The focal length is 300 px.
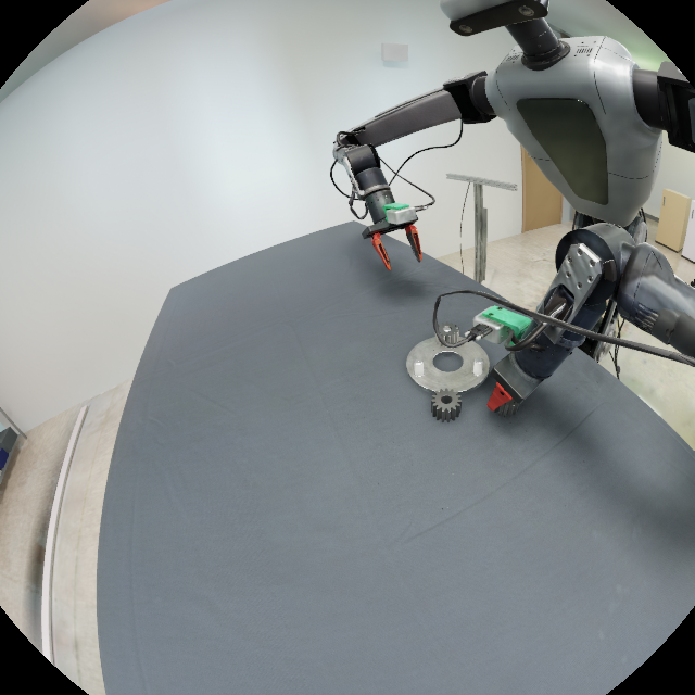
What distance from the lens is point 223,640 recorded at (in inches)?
7.64

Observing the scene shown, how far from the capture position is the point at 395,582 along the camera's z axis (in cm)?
23.7

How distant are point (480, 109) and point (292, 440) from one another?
0.715 metres

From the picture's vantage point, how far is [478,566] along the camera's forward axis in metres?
0.229

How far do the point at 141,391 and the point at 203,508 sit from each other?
39.7 cm

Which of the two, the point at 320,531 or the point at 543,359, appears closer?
the point at 543,359

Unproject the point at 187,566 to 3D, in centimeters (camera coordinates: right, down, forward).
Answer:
(-20.5, 28.0, 27.0)

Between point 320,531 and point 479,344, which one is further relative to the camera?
point 479,344

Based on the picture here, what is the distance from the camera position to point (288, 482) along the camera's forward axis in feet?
1.178

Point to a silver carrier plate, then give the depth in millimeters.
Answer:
(427,371), 456 millimeters

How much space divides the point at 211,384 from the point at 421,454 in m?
0.422

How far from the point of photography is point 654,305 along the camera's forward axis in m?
0.123

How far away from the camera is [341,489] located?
0.340 meters

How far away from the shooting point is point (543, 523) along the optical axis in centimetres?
24.0

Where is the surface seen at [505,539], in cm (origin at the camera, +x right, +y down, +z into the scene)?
(16.9, 20.6, 24.3)

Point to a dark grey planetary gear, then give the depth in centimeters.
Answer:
(450,407), 37.2 centimeters

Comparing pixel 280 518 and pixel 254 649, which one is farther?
pixel 280 518

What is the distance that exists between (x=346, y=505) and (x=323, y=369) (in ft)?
0.835

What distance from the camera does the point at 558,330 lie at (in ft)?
0.714
